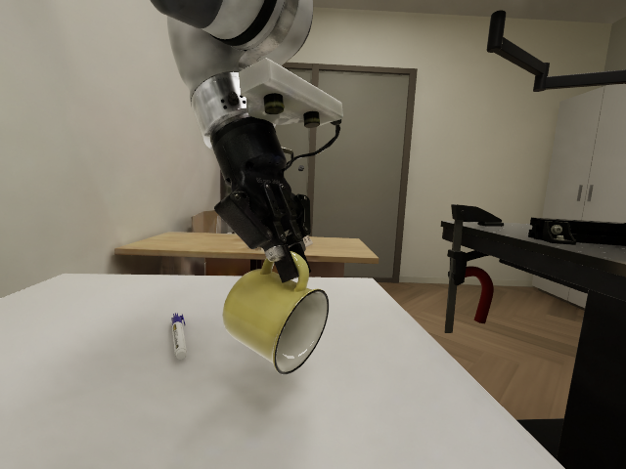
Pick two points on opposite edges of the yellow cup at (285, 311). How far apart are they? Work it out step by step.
True size ≈ 12.1 cm
Edges: (241, 277), (320, 338)
Size in pixels = √((320 − 241)² + (338 − 277)²) = 100 px
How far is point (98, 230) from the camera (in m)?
1.290
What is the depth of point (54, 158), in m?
1.053
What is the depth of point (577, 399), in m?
0.392
